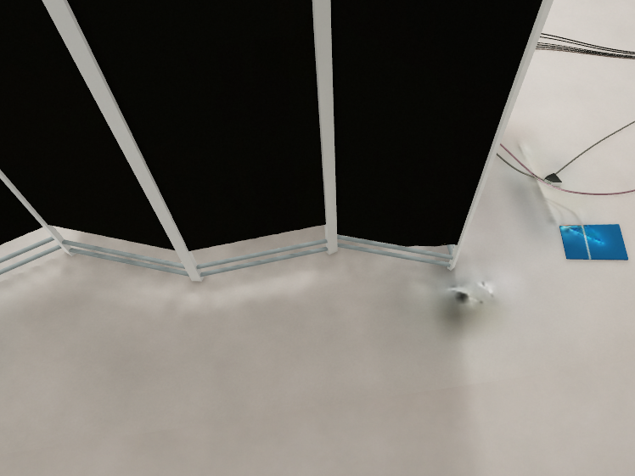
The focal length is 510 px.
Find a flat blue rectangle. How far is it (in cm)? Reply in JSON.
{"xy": [575, 236], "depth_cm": 214.6}
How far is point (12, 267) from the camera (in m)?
1.907
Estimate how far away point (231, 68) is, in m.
1.216
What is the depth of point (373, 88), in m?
1.332
